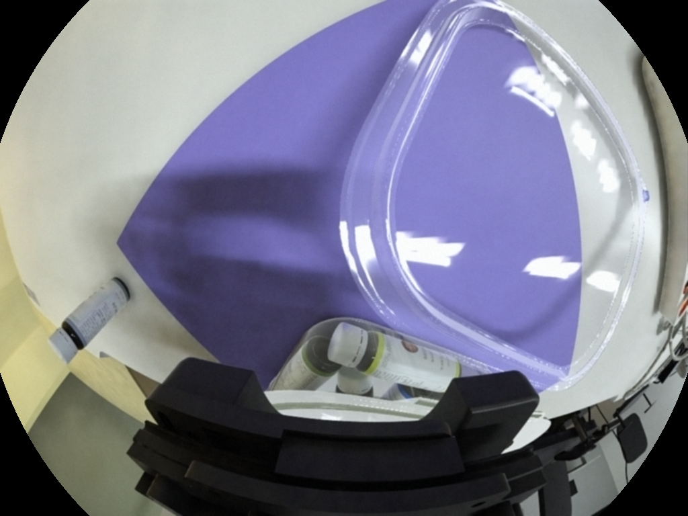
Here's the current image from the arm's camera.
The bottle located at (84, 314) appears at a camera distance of 9.8 cm.
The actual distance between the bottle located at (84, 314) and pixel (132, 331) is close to 7.9 cm.
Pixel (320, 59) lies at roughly 7.8 cm from the camera.
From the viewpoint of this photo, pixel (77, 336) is 8.7 cm away.
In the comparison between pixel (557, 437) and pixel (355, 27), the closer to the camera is pixel (355, 27).
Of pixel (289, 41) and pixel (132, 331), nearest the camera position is pixel (289, 41).
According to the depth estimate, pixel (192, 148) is 9.5 cm from the camera.
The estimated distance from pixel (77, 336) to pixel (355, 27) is 22.5 cm.
